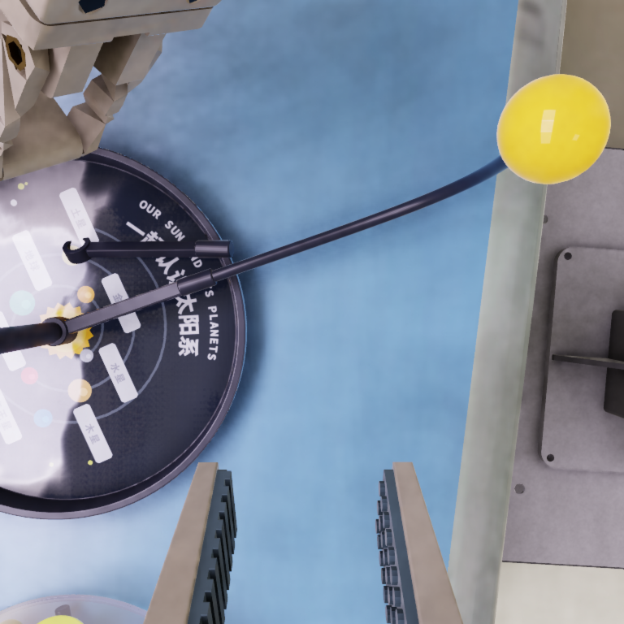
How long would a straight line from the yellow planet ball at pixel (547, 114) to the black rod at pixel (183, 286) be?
4.7 inches
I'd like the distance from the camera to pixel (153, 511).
8.0 inches
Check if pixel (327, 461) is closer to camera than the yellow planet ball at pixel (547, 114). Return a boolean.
False
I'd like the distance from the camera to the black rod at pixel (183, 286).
7.1 inches
